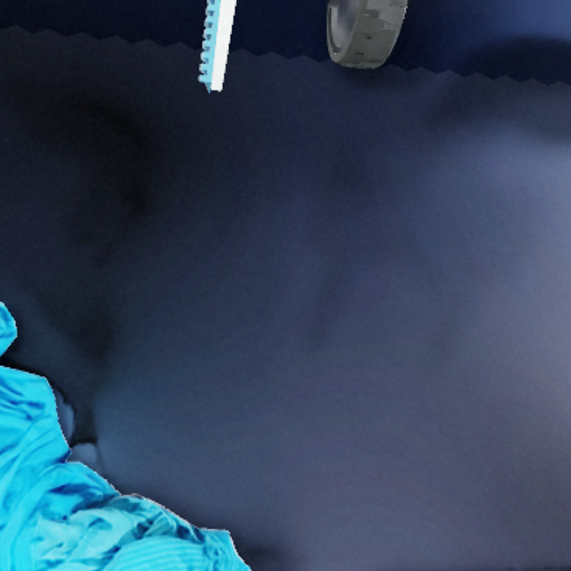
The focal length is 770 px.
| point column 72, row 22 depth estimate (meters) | 0.81 |
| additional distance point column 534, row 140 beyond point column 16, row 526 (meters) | 0.31 |
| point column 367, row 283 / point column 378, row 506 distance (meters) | 0.20 |
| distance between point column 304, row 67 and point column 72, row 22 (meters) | 0.26 |
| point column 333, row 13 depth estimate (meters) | 0.86 |
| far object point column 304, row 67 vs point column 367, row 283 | point column 304, row 67 |
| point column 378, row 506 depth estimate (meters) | 0.64 |
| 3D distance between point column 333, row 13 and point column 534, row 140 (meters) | 0.27 |
